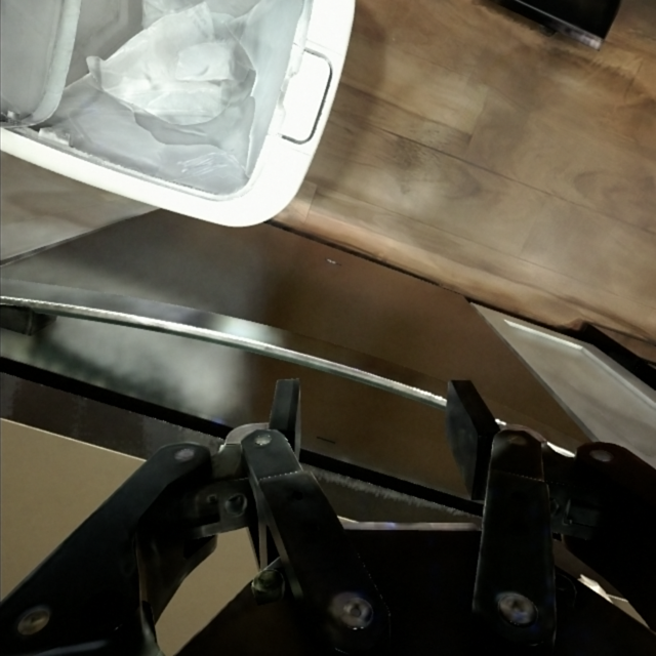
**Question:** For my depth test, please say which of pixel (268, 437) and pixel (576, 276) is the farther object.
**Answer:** pixel (576, 276)

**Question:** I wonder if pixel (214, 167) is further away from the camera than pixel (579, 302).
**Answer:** Nope

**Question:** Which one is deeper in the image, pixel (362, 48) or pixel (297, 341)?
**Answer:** pixel (362, 48)

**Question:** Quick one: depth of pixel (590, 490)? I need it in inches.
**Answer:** 5

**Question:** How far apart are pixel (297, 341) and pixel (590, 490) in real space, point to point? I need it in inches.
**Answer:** 10

